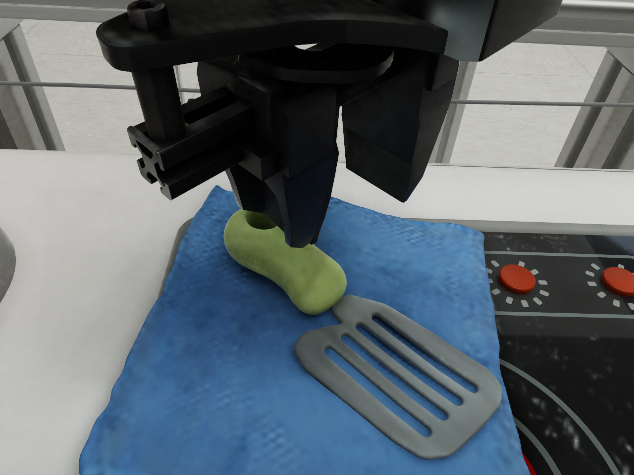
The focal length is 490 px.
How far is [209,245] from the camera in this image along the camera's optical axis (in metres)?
0.165

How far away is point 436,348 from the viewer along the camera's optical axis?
0.137 metres

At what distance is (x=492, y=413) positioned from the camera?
12.4 cm

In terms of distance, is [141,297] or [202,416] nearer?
[202,416]

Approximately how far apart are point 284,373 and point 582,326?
0.318ft

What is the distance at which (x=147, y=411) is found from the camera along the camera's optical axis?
0.122 m

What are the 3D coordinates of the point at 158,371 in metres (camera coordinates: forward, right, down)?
(0.130, -0.042, 0.036)

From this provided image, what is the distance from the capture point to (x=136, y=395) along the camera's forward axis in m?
0.125

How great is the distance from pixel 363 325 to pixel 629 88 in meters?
0.304

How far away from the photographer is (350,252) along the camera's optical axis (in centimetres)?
16.1

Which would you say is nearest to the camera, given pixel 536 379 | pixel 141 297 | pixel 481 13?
pixel 481 13

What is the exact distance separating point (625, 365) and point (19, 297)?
0.621 ft

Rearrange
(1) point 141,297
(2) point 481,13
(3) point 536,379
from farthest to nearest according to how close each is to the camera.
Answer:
(1) point 141,297 → (3) point 536,379 → (2) point 481,13

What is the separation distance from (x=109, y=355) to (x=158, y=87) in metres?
0.100

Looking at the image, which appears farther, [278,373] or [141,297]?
[141,297]

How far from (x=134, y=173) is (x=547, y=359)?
172 millimetres

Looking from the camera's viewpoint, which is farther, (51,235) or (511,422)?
(51,235)

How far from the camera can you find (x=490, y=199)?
208 millimetres

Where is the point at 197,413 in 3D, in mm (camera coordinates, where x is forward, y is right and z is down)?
(122, -30, 44)

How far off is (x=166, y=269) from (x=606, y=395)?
14.0 cm

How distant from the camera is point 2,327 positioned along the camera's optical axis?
15.0 centimetres

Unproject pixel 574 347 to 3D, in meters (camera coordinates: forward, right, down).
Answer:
(0.150, 0.079, 0.034)

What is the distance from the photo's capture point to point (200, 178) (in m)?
0.086
